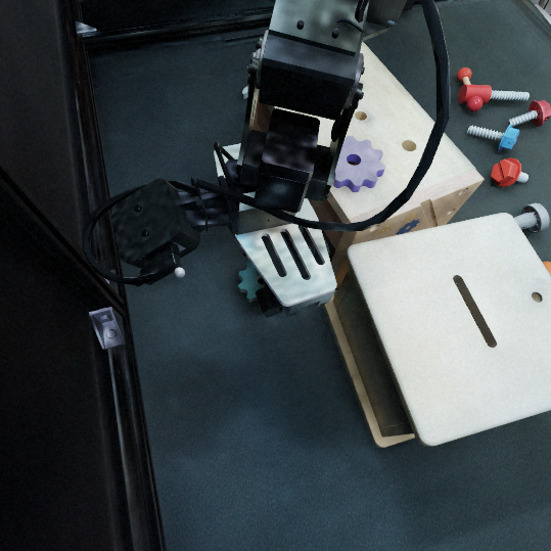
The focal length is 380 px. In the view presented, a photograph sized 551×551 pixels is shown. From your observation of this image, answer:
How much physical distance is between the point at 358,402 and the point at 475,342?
5.07 inches

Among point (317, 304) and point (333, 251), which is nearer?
point (317, 304)

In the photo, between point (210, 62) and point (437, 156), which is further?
point (210, 62)

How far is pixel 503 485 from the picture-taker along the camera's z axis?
33.4 cm

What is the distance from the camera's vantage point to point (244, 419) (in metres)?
0.35

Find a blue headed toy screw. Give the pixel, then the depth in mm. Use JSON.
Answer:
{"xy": [509, 139], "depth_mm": 477}

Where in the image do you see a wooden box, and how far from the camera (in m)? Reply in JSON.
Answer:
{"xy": [466, 361], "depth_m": 0.263}

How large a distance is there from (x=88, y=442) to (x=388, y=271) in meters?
0.26

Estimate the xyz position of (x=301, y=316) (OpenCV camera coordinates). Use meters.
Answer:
(0.027, 0.042, 0.392)

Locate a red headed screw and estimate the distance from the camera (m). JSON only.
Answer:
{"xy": [513, 168], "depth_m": 0.451}

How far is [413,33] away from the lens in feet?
1.99

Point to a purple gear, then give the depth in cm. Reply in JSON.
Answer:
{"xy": [371, 156], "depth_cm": 30.9}

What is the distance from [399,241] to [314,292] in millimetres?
94

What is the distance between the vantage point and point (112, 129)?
49.1 cm

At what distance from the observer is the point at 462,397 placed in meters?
0.25

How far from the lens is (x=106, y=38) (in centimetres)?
54.4

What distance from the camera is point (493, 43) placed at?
0.60m

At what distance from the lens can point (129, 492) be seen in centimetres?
30.3

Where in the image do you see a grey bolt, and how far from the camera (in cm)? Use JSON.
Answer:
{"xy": [540, 221], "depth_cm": 42.2}

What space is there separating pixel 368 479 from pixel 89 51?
663 mm

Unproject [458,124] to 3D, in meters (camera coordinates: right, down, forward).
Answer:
(0.255, -0.211, 0.521)

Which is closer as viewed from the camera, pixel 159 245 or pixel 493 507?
pixel 159 245
